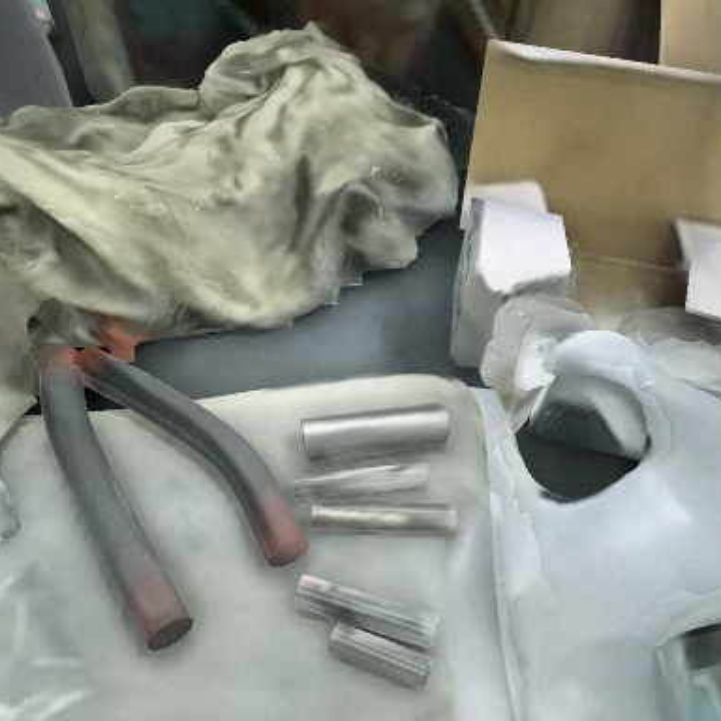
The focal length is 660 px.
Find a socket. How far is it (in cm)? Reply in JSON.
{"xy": [429, 517], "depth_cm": 20.3}
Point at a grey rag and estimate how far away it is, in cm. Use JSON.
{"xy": [305, 201], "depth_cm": 26.4}
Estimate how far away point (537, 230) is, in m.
0.224
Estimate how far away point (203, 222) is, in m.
0.247
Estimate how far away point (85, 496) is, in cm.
19.6
